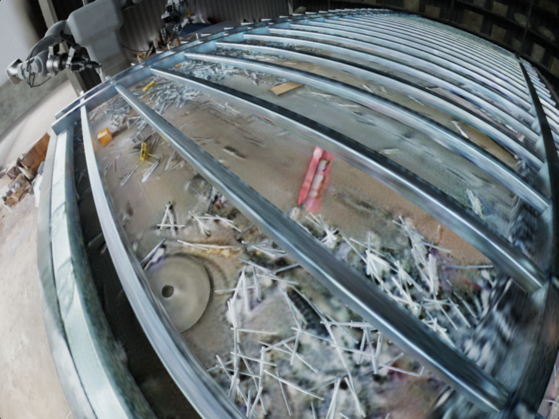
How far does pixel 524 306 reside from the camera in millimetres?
132

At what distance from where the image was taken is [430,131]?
0.269 m

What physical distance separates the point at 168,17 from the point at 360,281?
1.127 m

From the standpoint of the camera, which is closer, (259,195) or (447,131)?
(259,195)

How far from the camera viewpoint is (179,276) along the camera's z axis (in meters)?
0.245

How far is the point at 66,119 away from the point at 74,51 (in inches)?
11.57

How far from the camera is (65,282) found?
7.87 inches

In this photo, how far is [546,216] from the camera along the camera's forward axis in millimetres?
163

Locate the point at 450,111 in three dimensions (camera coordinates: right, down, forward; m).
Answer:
(0.299, -0.171, 0.321)

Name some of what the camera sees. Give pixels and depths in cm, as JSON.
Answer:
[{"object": "red stick", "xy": [309, 177], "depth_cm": 31.1}, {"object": "silver metal beam", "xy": [76, 283], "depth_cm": 20.0}]

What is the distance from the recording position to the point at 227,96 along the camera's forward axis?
1.194 ft

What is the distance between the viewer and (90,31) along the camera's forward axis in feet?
2.418

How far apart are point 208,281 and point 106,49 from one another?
1464 millimetres

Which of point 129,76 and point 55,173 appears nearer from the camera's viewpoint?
point 55,173

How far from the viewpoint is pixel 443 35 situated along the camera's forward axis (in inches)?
34.55

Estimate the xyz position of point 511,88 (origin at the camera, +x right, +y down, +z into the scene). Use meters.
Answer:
(0.756, -0.395, 0.448)

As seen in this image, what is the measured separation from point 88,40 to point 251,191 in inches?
56.92

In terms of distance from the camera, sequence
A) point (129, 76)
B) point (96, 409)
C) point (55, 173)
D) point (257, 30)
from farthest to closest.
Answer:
point (257, 30) > point (129, 76) > point (55, 173) > point (96, 409)
